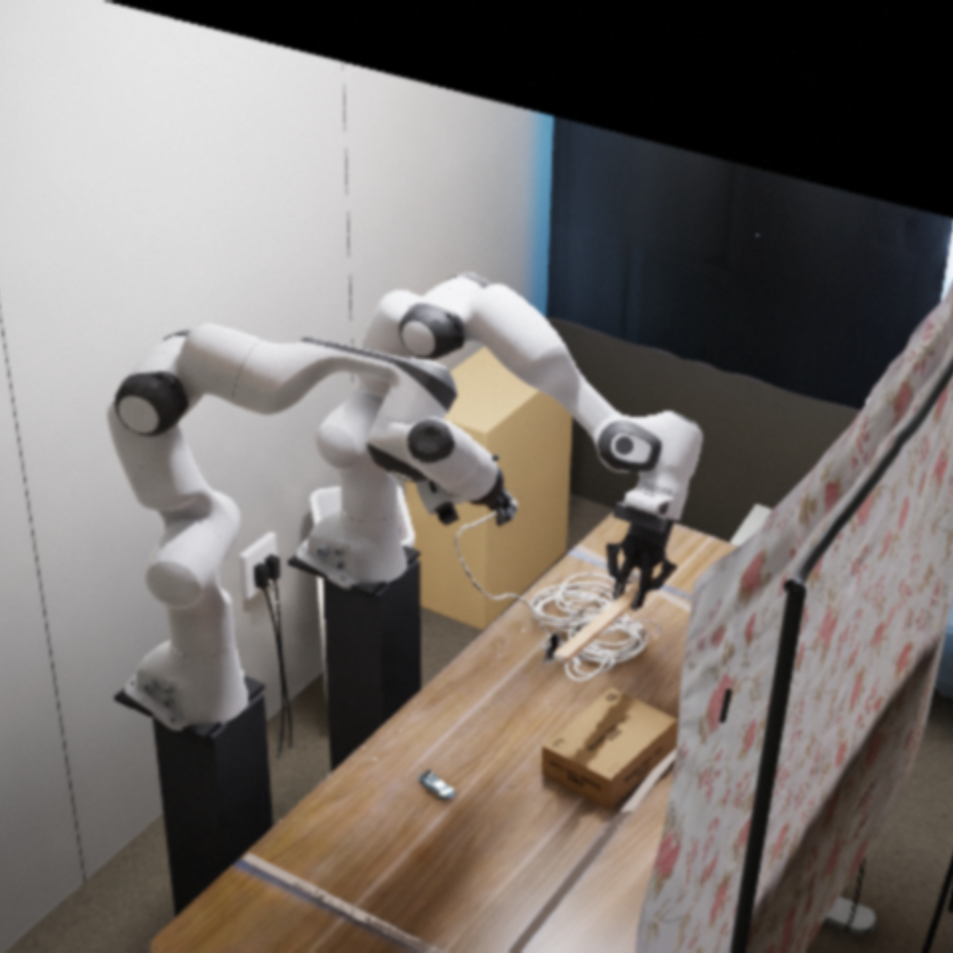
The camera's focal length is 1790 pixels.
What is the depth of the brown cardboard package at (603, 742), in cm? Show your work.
True size ≈ 15.7 cm
Endpoints: (579, 715), (639, 780)
Size in pixels = √((639 - 579)² + (780 - 715)²) = 88 px
Depth = focal length · true size / size in pixels = 1790 · 15.7 / 88 = 319.4 cm
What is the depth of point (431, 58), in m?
1.516
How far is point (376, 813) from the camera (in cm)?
298.3
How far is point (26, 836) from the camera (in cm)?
376.0
